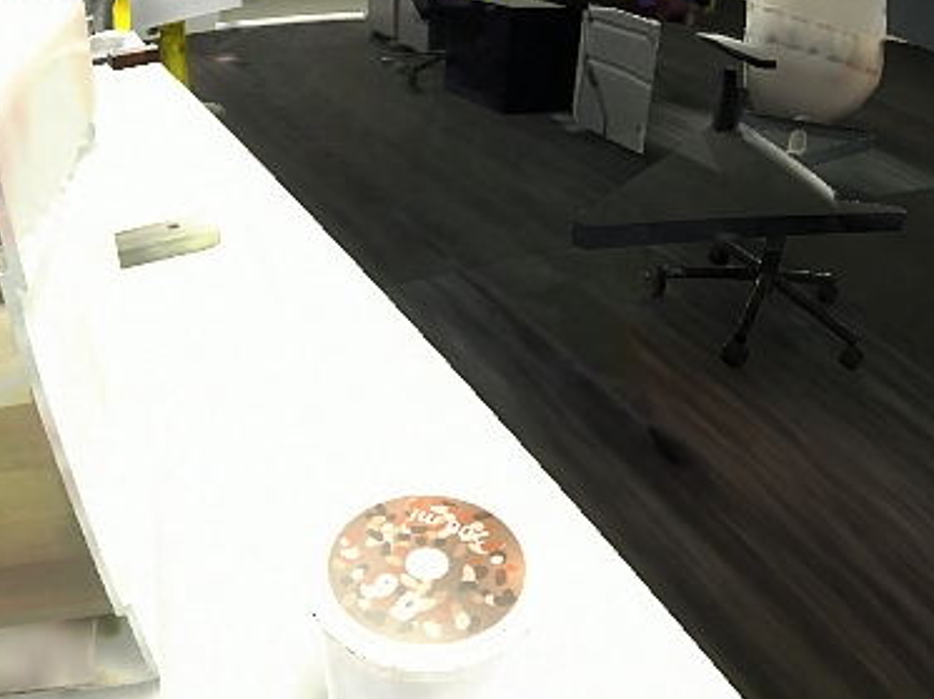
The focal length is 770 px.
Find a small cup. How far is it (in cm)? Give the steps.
Position in the image: (414, 564)
Opposite edges: (303, 555), (505, 666)
Apparent span = sqrt((505 - 303)^2 + (666 - 555)^2) = 230 px
Actual span ≈ 4.3 cm
Depth = focal length * actual span / apparent span = 770 * 4.3 / 230 = 14.4 cm
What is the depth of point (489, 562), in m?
0.140
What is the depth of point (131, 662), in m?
0.170
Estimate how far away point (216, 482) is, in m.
0.225
